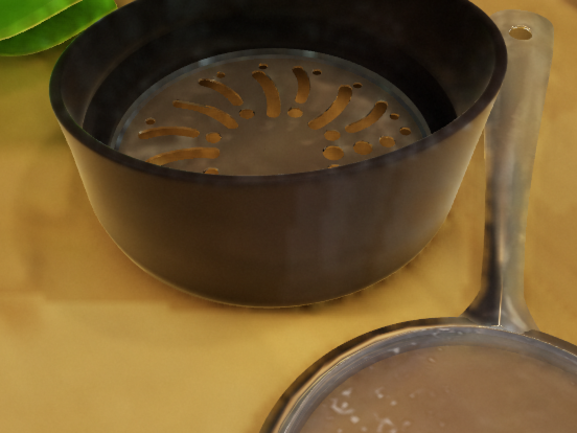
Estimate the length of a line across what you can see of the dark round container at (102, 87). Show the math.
True span ~ 6.8 cm
Opposite edges: (72, 153), (473, 153)
Span in pixels = 473 - 72 = 401 px
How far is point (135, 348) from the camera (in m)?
0.139
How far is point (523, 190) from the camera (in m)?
0.161
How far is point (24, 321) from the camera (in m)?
0.142
